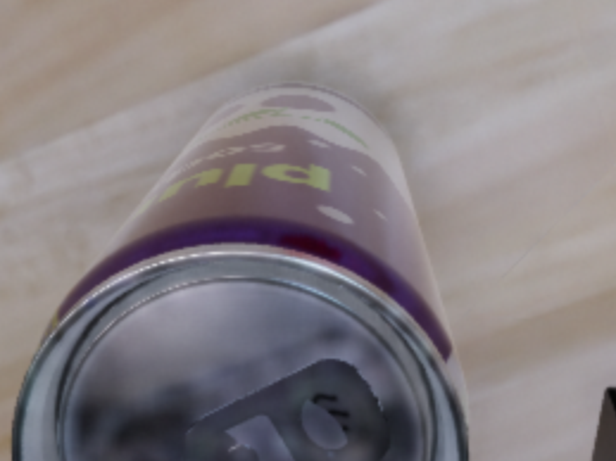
Operator: checking depth order, the soda can @ <236, 314> or the surface at <274, 13> nearer the camera?
1. the soda can @ <236, 314>
2. the surface at <274, 13>
Robot: 1. the soda can @ <236, 314>
Operator: How far are the soda can @ <236, 314> and the surface at <274, 13> from each other?
1. 21.6 centimeters
2. 13.4 centimeters
Robot: 2. 13.4 centimeters
Operator: What's the distance from my viewpoint to the surface at <362, 321>?
1. 10.3 centimeters
2. 15.7 centimeters
3. 23.8 centimeters
Robot: 1. 10.3 centimeters
Operator: Estimate how far from the lens the surface at <27, 300> is.
1. 24.4 centimeters
2. 80.4 centimeters
3. 44.3 centimeters
Robot: 1. 24.4 centimeters
Operator: Could you estimate how far the surface at <210, 288> is from the camera?
1. 6.6 centimeters
2. 24.2 centimeters
3. 10.2 centimeters
4. 15.7 centimeters
Robot: 3. 10.2 centimeters
Operator: Determine whether the surface at <139, 134> is positioned farther from the camera than the surface at <384, 362>.
1. No
2. Yes
Robot: 2. Yes
Operator: Please report the distance between the lens and the surface at <484, 77>.
1. 22.5 centimeters
2. 84.4 centimeters
3. 43.5 centimeters
Robot: 1. 22.5 centimeters
